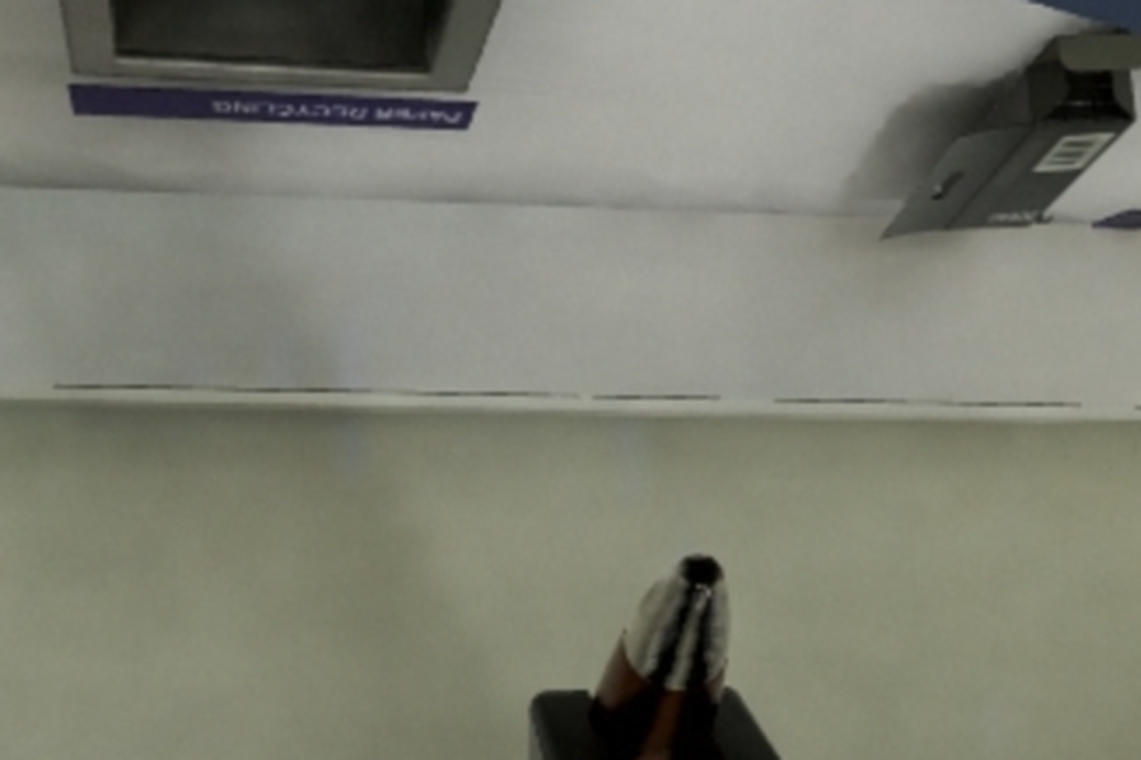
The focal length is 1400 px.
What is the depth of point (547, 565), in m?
0.704
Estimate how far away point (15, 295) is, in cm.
66.9
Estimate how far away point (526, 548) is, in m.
0.704
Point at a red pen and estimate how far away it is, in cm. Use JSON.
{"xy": [652, 730], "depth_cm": 14.3}
